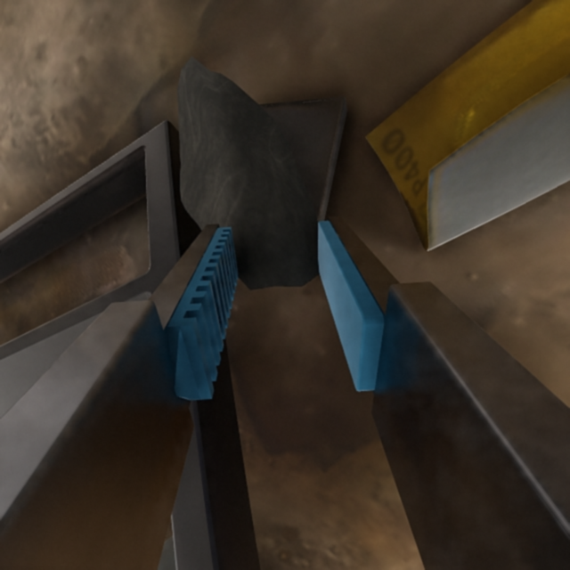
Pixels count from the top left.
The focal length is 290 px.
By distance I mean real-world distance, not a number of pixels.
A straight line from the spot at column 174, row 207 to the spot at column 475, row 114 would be 0.129 metres long.
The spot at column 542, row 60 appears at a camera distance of 0.112 metres.
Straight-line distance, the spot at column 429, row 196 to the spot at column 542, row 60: 0.086 metres.
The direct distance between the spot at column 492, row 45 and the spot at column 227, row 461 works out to 0.179 metres.
